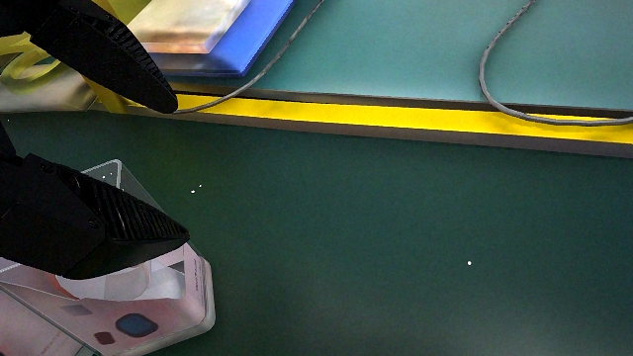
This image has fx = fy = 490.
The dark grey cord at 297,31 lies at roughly fifty-seven centimetres from the camera.
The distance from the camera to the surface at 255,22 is sixty centimetres.
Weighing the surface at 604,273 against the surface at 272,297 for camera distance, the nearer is the surface at 604,273.
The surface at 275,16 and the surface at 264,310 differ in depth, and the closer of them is the surface at 264,310.
